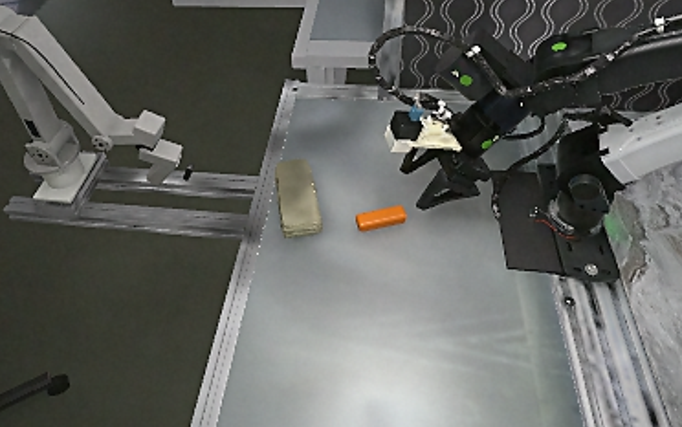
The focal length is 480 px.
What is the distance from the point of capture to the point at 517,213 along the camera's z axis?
29.81 inches

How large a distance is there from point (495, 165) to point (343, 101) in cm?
30.2

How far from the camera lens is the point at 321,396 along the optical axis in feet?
1.998

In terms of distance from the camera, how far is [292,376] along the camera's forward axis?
62.2 centimetres

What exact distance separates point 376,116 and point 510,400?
1.643 ft

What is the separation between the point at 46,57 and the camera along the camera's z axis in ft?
1.777

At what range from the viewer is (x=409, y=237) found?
2.423 feet

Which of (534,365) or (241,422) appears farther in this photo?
(534,365)

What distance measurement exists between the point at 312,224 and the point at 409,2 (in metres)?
0.407

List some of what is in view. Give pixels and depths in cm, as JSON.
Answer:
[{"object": "folded beige cloth", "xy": [292, 209], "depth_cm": 73.4}]

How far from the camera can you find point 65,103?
58.7cm

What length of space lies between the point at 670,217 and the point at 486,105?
14.35 inches

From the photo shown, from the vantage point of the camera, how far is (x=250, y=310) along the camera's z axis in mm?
671

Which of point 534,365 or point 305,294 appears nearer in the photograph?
point 534,365

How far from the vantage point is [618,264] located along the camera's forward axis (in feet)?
2.354

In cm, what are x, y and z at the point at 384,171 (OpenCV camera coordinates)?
(6.7, -7.7, 81.5)

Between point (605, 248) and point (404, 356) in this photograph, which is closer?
point (404, 356)

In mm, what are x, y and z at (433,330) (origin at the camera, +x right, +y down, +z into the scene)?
(112, 141, 656)
